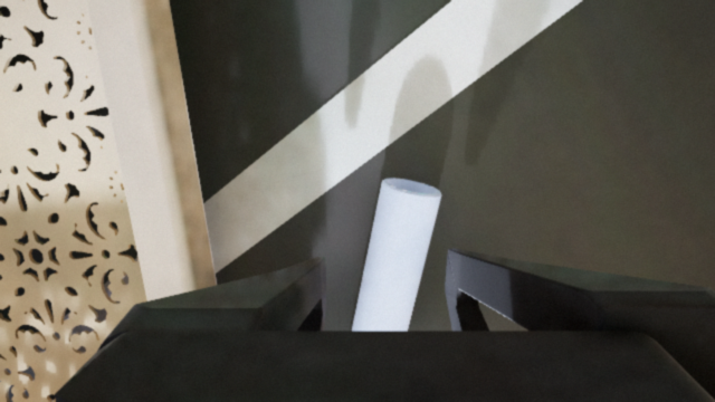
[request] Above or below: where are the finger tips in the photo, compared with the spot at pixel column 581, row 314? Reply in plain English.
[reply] In the photo, the finger tips are above the spot at pixel column 581, row 314.
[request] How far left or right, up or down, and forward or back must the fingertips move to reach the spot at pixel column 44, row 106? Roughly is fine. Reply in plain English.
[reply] Travel 12 centimeters left, 4 centimeters up and 4 centimeters forward.
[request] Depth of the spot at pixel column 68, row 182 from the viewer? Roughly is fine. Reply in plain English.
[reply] Somewhere near 17 centimeters.
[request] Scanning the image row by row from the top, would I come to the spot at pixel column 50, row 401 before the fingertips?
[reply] No.
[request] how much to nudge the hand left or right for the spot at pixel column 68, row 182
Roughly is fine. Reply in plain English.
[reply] Probably 12 centimeters left.
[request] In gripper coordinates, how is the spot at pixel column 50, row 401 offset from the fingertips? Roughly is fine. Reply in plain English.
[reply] Head 14 centimeters left, 8 centimeters down and 3 centimeters forward.
